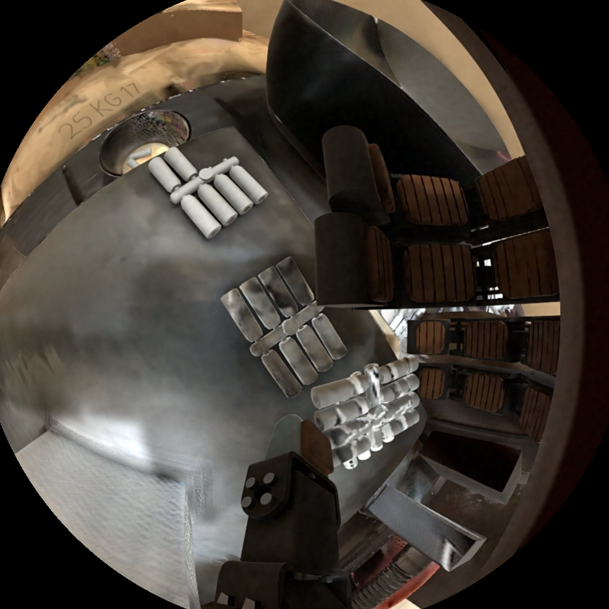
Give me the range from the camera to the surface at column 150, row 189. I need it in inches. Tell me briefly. Estimated at 3.7 inches.
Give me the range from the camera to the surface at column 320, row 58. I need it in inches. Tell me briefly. 4.3 inches from the camera.
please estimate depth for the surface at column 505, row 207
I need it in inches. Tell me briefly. 1.8 inches from the camera.
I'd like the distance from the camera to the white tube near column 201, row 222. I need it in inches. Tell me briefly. 3.9 inches or so.
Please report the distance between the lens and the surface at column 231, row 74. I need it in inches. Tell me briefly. Close to 9.5 inches.
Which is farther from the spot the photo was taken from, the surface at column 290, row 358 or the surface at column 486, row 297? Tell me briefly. The surface at column 290, row 358 is deeper.
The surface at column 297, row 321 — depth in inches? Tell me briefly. The depth is 4.5 inches.
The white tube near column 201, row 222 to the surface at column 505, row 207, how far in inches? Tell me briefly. ~5.0 inches
